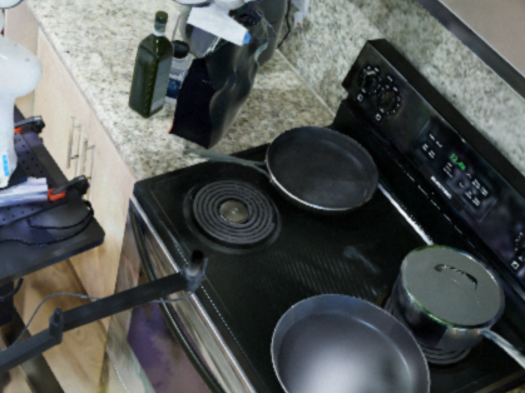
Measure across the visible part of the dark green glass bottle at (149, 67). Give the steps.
Physical size: about 9.3 cm
Edge pixels: (134, 65), (170, 72)
Size in pixels = sqrt((170 - 134)^2 + (72 - 65)^2) = 37 px
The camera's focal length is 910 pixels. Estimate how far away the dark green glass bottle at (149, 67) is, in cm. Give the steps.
Distance = focal length * physical size / size in pixels = 910 * 9.3 / 37 = 228.7 cm
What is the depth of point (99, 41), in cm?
258.3
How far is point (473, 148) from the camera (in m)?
1.953
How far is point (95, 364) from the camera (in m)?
2.789
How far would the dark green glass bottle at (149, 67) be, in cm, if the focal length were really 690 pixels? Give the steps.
Distance = focal length * physical size / size in pixels = 690 * 9.3 / 37 = 173.4 cm
